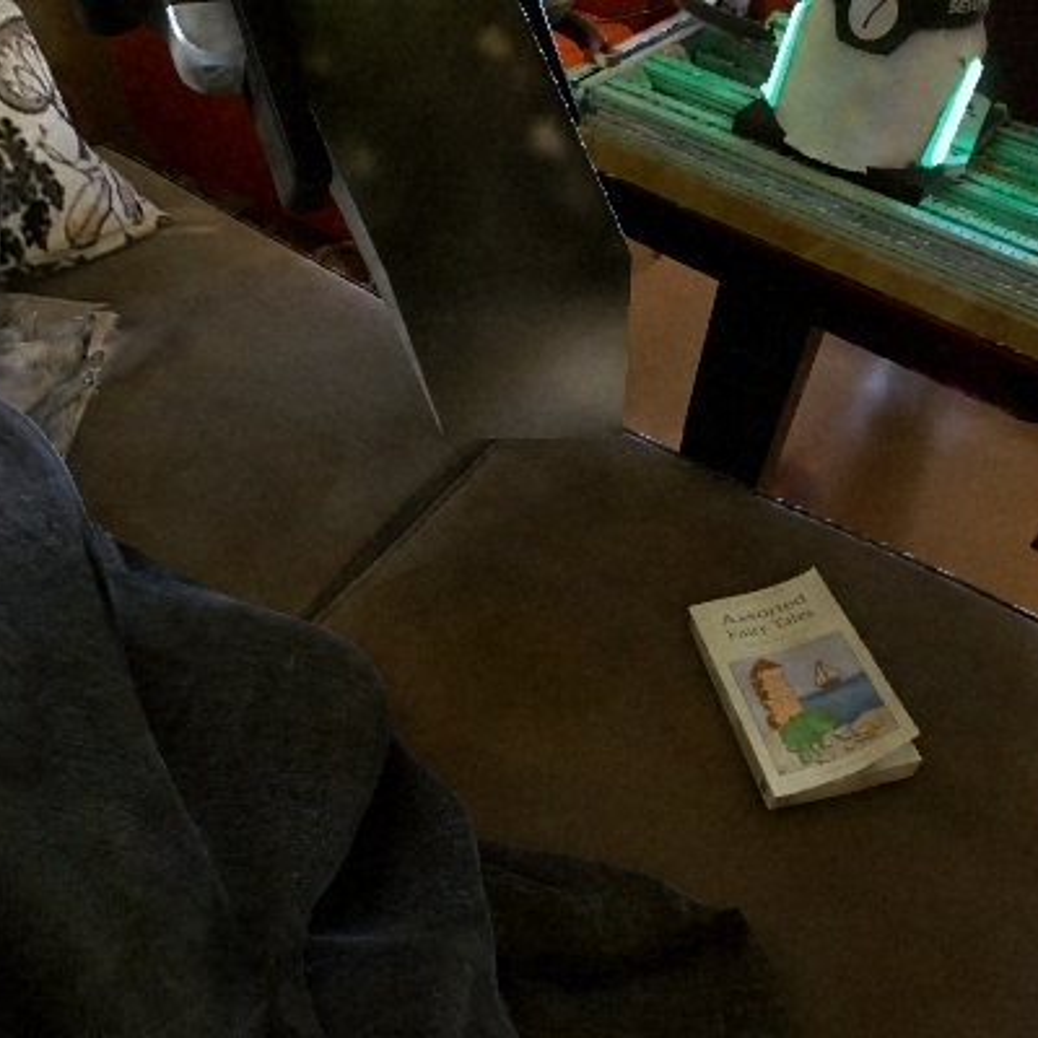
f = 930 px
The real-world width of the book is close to 13.1 centimeters.
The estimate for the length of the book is 19.5 centimeters.
